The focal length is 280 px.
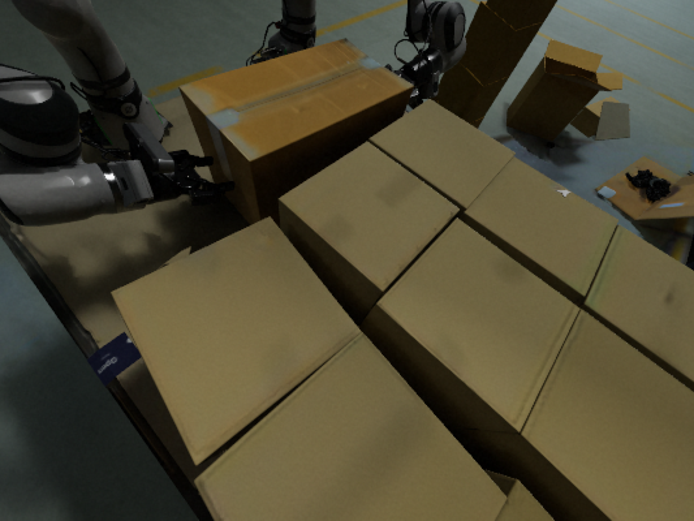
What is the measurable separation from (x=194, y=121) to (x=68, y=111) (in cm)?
24.7

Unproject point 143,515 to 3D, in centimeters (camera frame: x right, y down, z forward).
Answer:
(-82.5, 102.7, 110.2)

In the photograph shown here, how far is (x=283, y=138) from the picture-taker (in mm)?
538

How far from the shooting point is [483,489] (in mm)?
343

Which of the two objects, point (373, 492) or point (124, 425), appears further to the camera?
point (124, 425)

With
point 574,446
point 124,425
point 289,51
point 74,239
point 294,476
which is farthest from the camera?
point 124,425

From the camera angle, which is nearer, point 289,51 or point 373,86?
point 373,86

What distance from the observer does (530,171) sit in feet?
2.18

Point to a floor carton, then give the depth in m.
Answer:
(490, 47), 1.765 m

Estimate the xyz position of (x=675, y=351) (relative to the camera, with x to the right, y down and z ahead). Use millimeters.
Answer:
(542, 150, 484)

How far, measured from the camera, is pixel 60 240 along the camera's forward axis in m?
0.65

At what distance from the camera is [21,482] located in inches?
42.69

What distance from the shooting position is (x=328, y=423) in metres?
0.35

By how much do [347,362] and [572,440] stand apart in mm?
319

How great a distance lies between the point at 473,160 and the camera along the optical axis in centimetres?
64.7

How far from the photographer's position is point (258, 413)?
347 millimetres

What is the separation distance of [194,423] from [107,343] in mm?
399

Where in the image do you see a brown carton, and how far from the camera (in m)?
(456,151), 0.652 m

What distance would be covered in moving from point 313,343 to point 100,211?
1.403 feet
